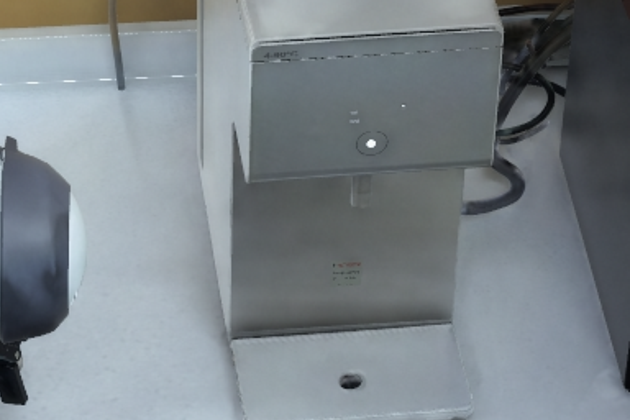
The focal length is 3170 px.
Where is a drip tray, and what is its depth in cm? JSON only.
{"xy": [320, 363], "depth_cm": 250.2}
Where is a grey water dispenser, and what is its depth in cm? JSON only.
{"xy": [286, 158], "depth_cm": 228.8}
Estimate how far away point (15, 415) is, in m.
2.496
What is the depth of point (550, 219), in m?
2.664
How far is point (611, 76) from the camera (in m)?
2.478
